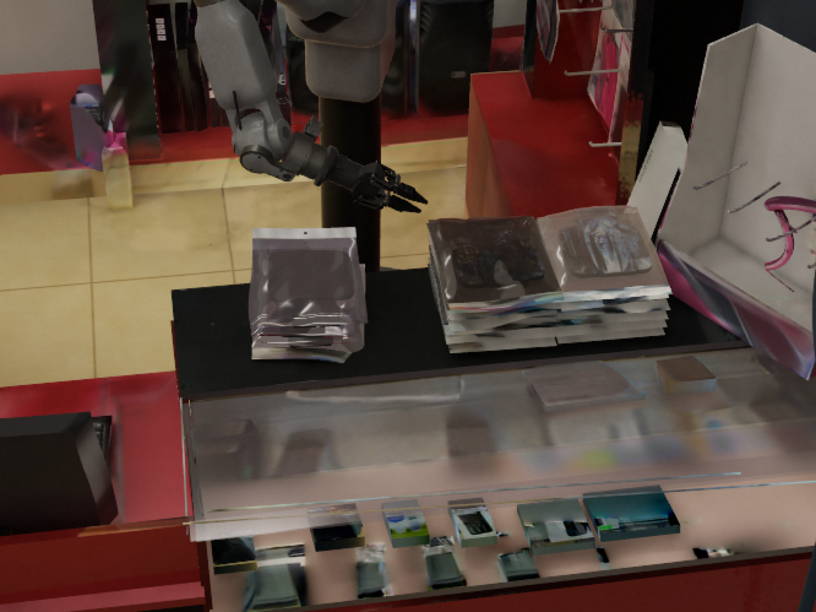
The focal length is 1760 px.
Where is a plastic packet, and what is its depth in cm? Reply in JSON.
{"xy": [288, 270], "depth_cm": 296.9}
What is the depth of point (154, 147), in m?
4.844
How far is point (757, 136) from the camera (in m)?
2.999
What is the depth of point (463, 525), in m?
2.876
